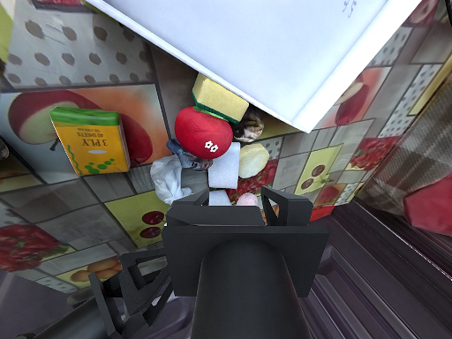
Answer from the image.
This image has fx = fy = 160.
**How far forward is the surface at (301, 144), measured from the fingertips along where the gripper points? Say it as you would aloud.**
one hundred fifty-four millimetres

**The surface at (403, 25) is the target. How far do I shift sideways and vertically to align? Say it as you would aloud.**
right: two hundred sixty-one millimetres and up: two hundred twelve millimetres

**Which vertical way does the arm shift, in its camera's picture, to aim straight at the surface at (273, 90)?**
up

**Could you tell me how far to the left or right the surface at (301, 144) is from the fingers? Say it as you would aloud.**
right: one hundred forty-eight millimetres

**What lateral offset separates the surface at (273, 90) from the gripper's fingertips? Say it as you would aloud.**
right: fifty-seven millimetres

